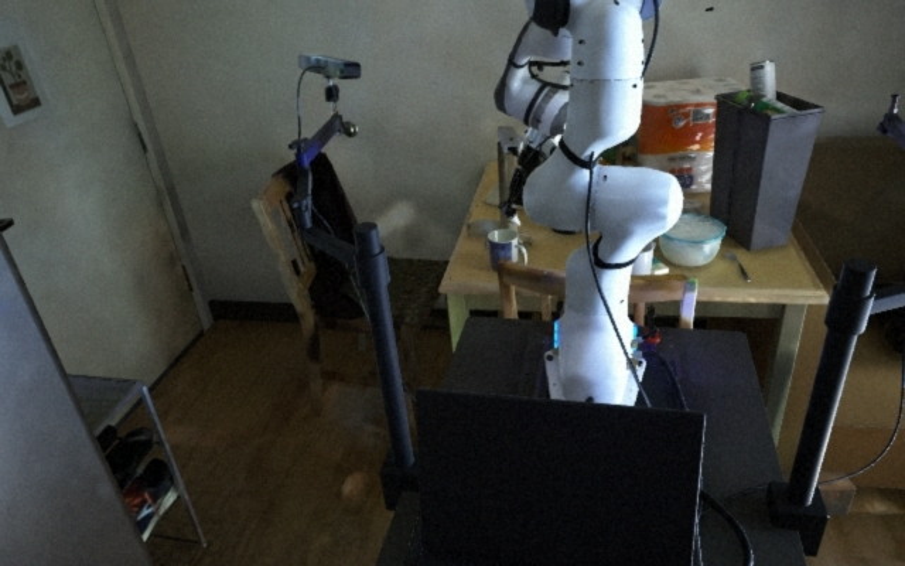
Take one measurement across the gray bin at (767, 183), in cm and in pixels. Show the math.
Physical size ≈ 22.6 cm
Edge pixels: (712, 169), (806, 173)
Size in pixels = sqrt((806 - 712)^2 + (173 - 169)^2) = 94 px
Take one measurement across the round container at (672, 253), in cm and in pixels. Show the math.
Physical size ≈ 12.9 cm
Edge pixels: (661, 249), (716, 252)
Size in pixels = sqrt((716 - 661)^2 + (252 - 249)^2) = 55 px
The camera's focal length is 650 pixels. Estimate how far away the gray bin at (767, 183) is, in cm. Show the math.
Distance = focal length * physical size / size in pixels = 650 * 22.6 / 94 = 156.3 cm
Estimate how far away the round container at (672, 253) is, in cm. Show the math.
Distance = focal length * physical size / size in pixels = 650 * 12.9 / 55 = 152.5 cm
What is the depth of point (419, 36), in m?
2.243
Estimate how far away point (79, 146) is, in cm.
222.8
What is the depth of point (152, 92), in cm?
255.4
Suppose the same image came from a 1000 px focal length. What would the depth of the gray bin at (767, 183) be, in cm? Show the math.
Distance = focal length * physical size / size in pixels = 1000 * 22.6 / 94 = 240.4 cm
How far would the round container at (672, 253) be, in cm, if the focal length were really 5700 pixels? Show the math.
Distance = focal length * physical size / size in pixels = 5700 * 12.9 / 55 = 1336.9 cm
